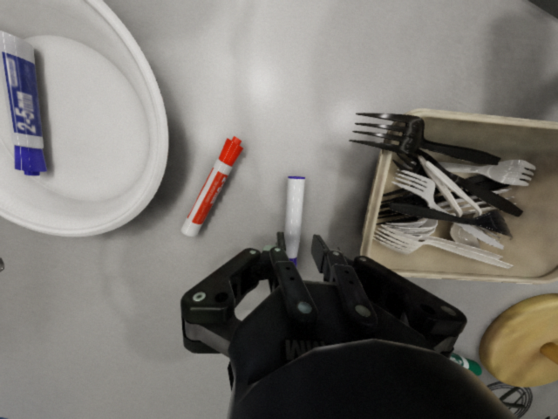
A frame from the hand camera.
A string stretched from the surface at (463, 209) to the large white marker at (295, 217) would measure 21 centimeters.
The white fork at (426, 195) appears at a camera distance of 16 centimeters.
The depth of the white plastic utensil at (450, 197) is 18 centimeters.
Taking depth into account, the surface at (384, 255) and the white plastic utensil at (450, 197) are 9 centimeters apart.
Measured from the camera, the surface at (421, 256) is 19 centimeters away.
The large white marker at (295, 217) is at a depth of 18 centimeters.
